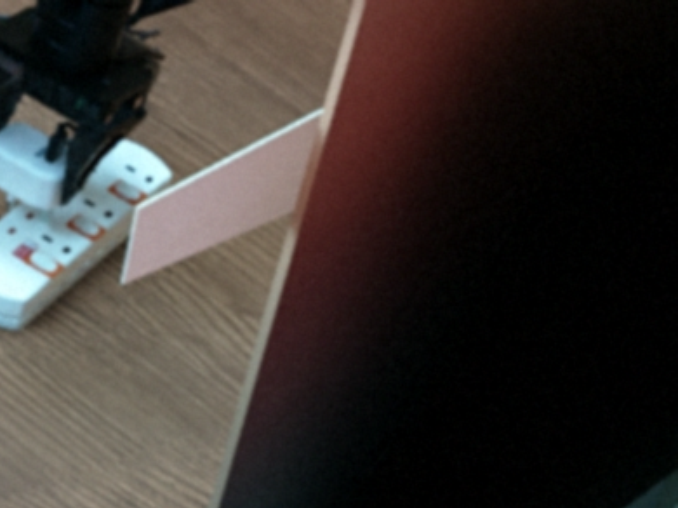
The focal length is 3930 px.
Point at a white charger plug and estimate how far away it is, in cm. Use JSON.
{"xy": [13, 164], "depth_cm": 264.6}
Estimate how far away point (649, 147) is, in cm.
231.8
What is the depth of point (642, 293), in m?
2.459
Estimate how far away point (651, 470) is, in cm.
268.3
